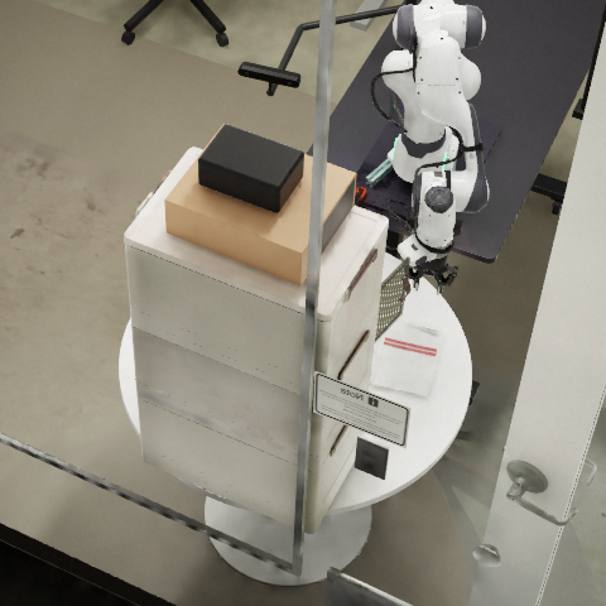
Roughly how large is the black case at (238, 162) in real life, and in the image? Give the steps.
Physical size ≈ 19.8 cm
Edges: (204, 150), (297, 185)
Size in the image = sqrt((297 - 204)^2 + (185 - 150)^2) = 99 px
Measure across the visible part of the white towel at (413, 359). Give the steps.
Physical size ≈ 15.9 cm
Edges: (376, 351), (436, 364)
Size in the image = sqrt((436 - 376)^2 + (364 - 351)^2) = 61 px
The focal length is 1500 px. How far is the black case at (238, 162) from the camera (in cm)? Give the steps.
Depth = focal length * physical size / size in the image = 1500 * 19.8 / 99 = 300.0 cm
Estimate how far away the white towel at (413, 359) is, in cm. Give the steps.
Depth = focal length * physical size / size in the image = 1500 * 15.9 / 61 = 391.0 cm
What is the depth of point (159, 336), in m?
3.24
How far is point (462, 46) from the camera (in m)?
3.56
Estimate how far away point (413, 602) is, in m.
4.25
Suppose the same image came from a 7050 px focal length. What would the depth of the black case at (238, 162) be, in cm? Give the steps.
Depth = focal length * physical size / size in the image = 7050 * 19.8 / 99 = 1410.0 cm
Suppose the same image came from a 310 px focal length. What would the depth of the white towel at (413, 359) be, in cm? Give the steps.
Depth = focal length * physical size / size in the image = 310 * 15.9 / 61 = 80.8 cm
